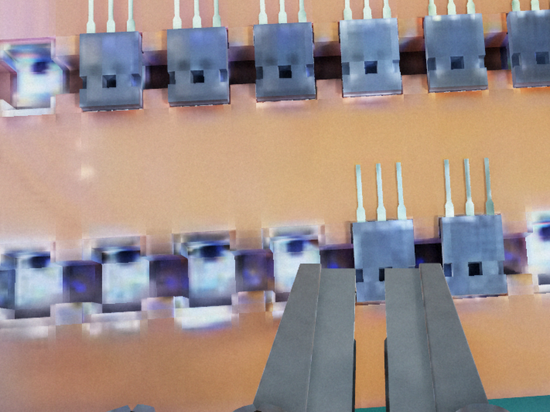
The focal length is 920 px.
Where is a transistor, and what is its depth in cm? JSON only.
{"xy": [109, 69], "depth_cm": 24.8}
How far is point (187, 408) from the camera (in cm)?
23.4
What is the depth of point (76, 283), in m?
0.25
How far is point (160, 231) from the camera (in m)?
0.24
